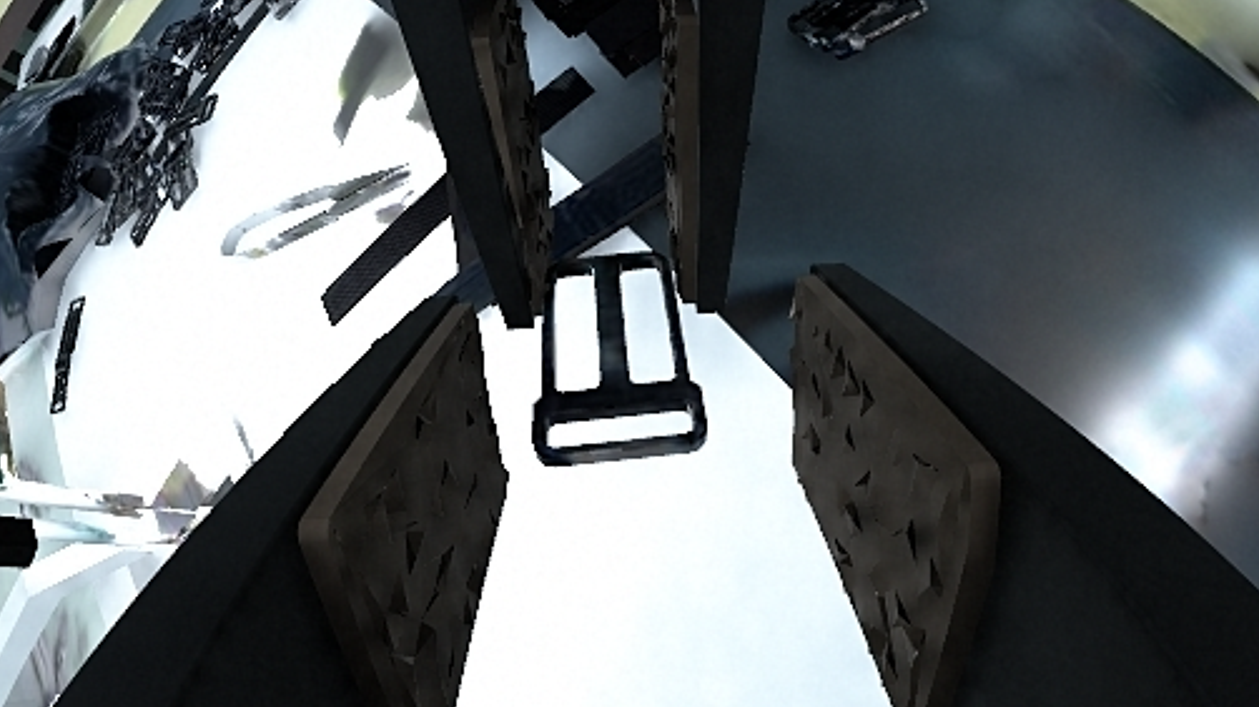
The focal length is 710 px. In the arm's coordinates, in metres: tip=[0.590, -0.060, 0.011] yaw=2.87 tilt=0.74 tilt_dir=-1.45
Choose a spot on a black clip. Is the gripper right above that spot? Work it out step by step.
Black clip: pixel (598, 399)
Spot straight below the gripper: (666, 403)
Offset right in the picture ~ -0.009 m
Offset up in the picture ~ 0.001 m
Picture right, in the arm's axes = (cos(yaw), sin(yaw)) = (cos(2.87), sin(2.87)) = (-0.963, 0.268)
Picture up, in the arm's axes = (-sin(yaw), cos(yaw)) = (-0.268, -0.963)
Move = offset right * picture right + offset up * picture up = -0.009 * (-0.963, 0.268) + 0.001 * (-0.268, -0.963) = (0.008, -0.003) m
New position = tip + move = (0.590, -0.060) + (0.008, -0.003) = (0.598, -0.063) m
Distance to move = sqrt(0.008**2 + (-0.003)**2) = 0.009 m
Lined up (within 0.02 m)? 0.009 < 0.02, so yes
